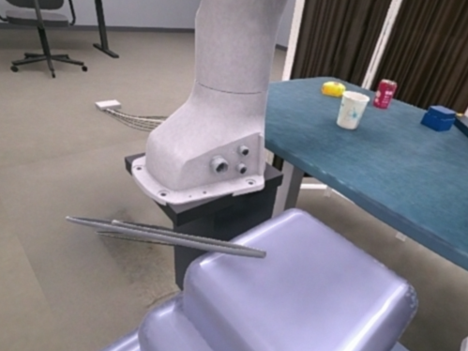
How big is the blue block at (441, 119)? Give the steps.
Real size ≈ 8.0 cm
Endpoints: (427, 112), (451, 124)
Size in the image = √((451 − 427)² + (124 − 112)²) = 27 px
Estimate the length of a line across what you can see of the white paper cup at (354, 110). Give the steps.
Real size ≈ 5.7 cm
Endpoints: (340, 108), (362, 112)
Size in the image = √((362 − 340)² + (112 − 108)²) = 22 px
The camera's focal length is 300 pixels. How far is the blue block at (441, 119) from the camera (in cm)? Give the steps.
Depth = focal length × real size / size in the image = 300 × 8.0 / 27 = 88.9 cm
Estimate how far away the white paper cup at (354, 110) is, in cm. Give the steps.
Depth = focal length × real size / size in the image = 300 × 5.7 / 22 = 77.7 cm
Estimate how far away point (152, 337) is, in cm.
33.1
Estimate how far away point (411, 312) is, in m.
0.323
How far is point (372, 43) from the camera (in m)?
1.372
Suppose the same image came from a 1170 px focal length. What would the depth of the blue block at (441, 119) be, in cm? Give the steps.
Depth = focal length × real size / size in the image = 1170 × 8.0 / 27 = 346.7 cm
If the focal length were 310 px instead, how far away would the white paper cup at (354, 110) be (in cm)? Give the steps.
Depth = focal length × real size / size in the image = 310 × 5.7 / 22 = 80.3 cm
